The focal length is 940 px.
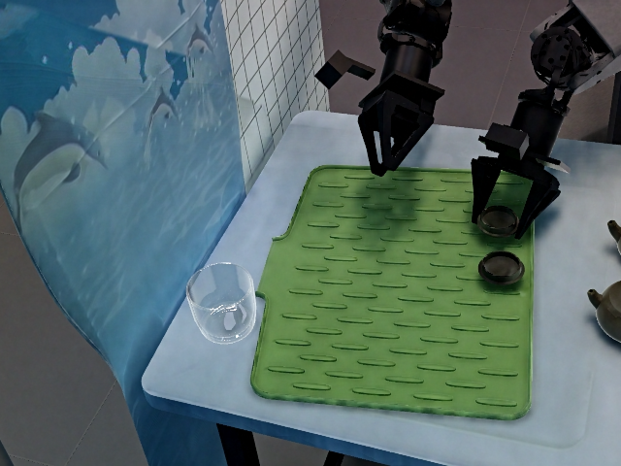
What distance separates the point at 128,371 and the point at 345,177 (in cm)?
40.5

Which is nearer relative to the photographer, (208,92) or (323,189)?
(208,92)

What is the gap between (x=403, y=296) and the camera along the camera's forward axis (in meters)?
1.100

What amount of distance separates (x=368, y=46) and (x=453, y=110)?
44.3 cm

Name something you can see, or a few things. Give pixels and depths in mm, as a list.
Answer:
- clear glass cup (227, 282): 1100 mm
- blue curtain (17, 213): 840 mm

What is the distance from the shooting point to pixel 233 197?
1278 millimetres

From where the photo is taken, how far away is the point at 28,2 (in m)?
0.802

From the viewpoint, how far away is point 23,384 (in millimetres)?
2041

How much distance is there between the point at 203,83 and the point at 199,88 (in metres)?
0.010

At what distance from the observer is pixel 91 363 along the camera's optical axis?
6.786ft

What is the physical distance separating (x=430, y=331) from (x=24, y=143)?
1.607 feet

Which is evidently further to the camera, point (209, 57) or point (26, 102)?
point (209, 57)

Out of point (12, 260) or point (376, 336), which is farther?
point (12, 260)

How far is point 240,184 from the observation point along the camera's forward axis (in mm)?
1298

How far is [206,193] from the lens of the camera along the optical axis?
119.0 cm

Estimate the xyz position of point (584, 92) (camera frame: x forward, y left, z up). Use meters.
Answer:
(1.926, -0.559, 0.286)

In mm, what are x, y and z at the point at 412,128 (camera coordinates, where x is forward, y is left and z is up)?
(1098, -119, 122)

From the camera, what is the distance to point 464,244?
1.158 metres
